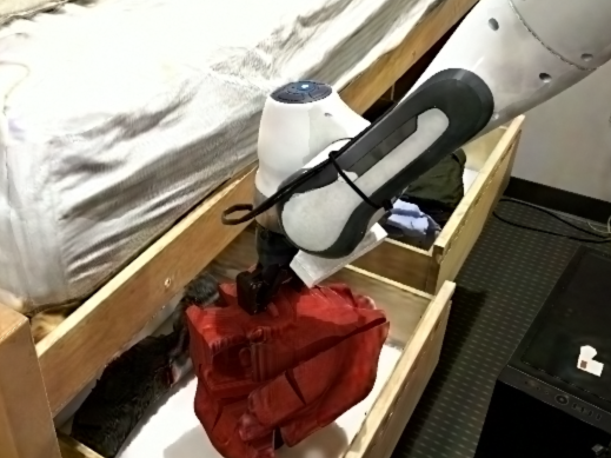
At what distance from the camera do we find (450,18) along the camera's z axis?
1.973 m

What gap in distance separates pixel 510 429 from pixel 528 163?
4.722 feet

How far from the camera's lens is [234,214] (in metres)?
1.163

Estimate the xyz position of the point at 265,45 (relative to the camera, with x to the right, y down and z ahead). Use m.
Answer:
(-0.065, -0.299, 1.121)

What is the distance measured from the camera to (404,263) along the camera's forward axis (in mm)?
1439

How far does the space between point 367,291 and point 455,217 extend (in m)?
0.238

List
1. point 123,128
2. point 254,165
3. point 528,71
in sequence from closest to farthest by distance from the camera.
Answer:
1. point 528,71
2. point 123,128
3. point 254,165

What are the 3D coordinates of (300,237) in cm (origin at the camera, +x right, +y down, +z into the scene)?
(-0.6, 0.8, 71.5)

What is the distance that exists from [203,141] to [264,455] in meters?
0.445

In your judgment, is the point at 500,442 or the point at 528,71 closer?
the point at 528,71

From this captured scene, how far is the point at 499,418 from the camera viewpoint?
153.8 centimetres

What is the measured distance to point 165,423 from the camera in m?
1.213

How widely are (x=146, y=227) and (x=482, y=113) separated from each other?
51.7 cm

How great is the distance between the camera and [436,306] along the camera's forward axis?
1.238 meters

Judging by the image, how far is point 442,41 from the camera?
2.599 metres

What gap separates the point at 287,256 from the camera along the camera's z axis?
886 mm

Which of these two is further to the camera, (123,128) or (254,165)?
(254,165)
